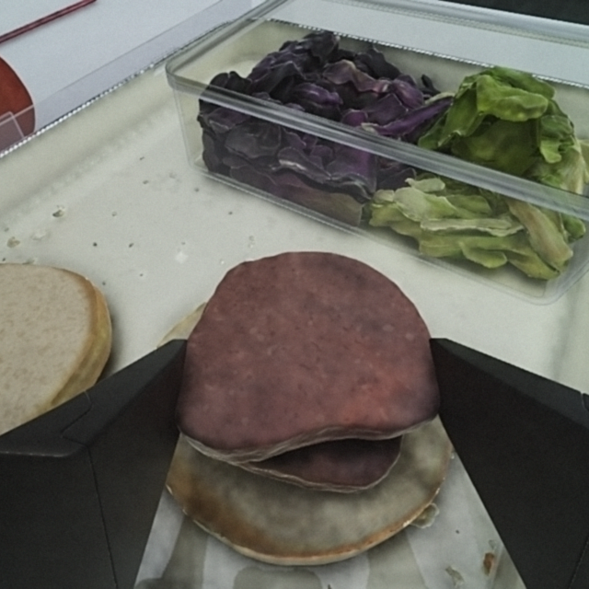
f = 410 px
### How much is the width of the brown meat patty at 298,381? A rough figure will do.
~6 cm

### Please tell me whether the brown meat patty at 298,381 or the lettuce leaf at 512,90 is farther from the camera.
the lettuce leaf

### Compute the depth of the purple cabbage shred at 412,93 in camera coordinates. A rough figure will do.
~22 cm

